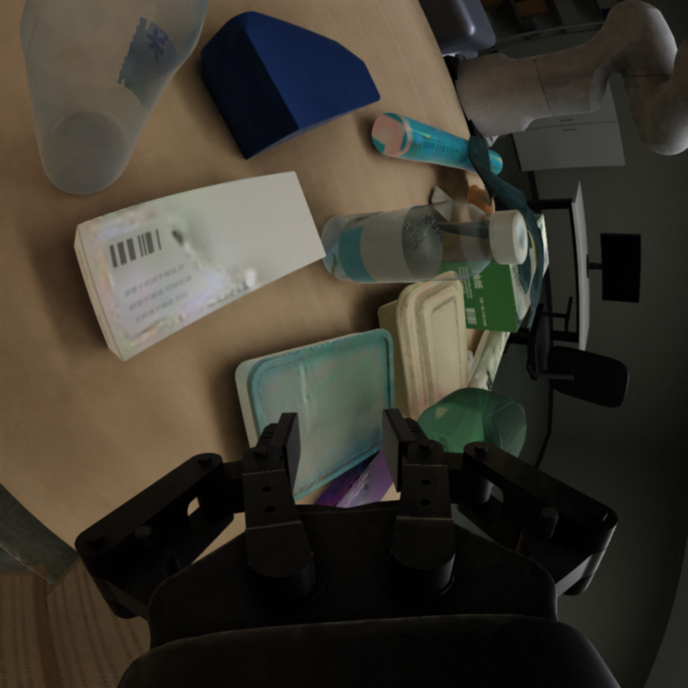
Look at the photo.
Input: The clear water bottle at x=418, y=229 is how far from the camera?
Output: roughly 204 millimetres
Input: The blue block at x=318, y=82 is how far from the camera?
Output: roughly 177 millimetres
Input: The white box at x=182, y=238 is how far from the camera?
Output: roughly 143 millimetres
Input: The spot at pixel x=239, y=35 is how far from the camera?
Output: roughly 137 millimetres
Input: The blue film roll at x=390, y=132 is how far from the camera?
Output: roughly 288 millimetres
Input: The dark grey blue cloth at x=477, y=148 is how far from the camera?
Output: roughly 377 millimetres
